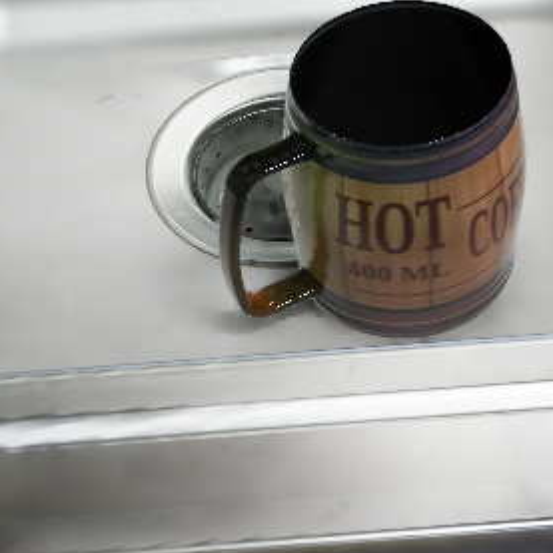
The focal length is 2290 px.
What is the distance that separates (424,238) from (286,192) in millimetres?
63

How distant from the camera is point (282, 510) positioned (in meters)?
0.685

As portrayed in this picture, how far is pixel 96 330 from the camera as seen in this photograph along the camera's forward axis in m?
0.931

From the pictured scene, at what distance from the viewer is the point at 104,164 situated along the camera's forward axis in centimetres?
99.3

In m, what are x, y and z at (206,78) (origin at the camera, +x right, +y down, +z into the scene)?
(-0.031, -0.089, 1.025)

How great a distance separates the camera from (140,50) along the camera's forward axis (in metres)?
1.033

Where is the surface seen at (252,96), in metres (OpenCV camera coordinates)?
(-0.011, -0.080, 1.019)

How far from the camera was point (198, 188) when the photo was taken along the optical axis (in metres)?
0.988

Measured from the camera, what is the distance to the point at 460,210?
0.864 meters

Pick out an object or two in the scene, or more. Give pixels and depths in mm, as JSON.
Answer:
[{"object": "brown mug", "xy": [404, 142], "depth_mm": 957}]

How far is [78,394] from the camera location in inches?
28.08

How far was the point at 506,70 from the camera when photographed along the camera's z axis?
35.08 inches
